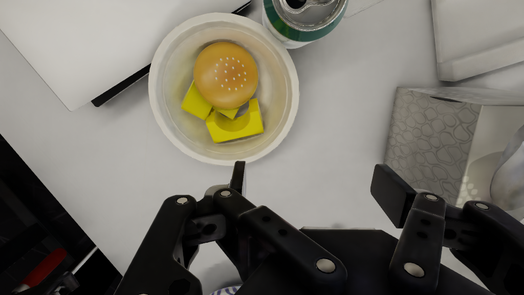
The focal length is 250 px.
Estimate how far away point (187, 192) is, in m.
0.358
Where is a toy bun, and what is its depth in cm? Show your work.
Location: (233, 78)
Edge pixels: (225, 41), (225, 108)
Size in pixels = 108 - 41 = 67 px
Actual size: about 7.2 cm
Depth = focal length * actual size / size in pixels = 250 * 7.2 / 67 = 26.9 cm
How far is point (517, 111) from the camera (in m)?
0.190
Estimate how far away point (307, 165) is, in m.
0.345
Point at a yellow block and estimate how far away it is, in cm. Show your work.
Location: (191, 106)
Edge pixels: (186, 93), (212, 106)
Size in pixels = sqrt((212 - 186)^2 + (106 - 93)^2) = 29 px
Actual size: about 3.3 cm
Depth = focal length * actual size / size in pixels = 250 * 3.3 / 29 = 28.4 cm
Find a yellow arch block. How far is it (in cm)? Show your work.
Location: (217, 121)
Edge pixels: (207, 127), (261, 115)
Size in pixels = sqrt((261 - 207)^2 + (127 - 115)^2) = 55 px
Actual size: about 6.2 cm
Depth = focal length * actual size / size in pixels = 250 * 6.2 / 55 = 28.2 cm
